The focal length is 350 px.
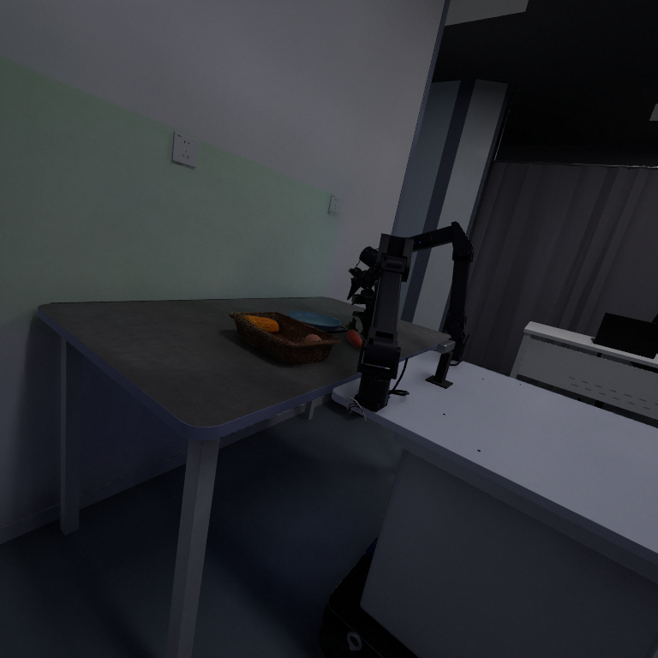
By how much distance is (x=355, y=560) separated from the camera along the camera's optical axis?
124.6cm

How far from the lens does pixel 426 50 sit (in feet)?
6.916

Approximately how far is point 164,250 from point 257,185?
18.73 inches

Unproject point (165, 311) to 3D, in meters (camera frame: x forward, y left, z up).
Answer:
(1.124, 0.529, 0.057)

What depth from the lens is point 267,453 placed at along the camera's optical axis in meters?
1.739

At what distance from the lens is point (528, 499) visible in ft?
1.796

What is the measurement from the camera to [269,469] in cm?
162.4

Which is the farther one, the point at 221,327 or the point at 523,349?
the point at 523,349

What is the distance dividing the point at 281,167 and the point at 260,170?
0.405ft

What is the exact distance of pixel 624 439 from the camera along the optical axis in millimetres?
821

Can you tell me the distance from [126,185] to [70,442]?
79.6cm

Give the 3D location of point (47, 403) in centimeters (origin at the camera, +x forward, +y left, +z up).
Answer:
(105.4, 85.5, -22.5)

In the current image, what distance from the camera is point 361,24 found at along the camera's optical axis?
5.310 ft

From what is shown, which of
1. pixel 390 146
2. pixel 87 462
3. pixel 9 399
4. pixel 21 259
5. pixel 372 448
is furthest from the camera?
pixel 390 146

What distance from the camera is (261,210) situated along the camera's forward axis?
148.0 centimetres

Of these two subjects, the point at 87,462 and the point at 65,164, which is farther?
the point at 87,462

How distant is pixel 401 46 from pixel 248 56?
1.120 m
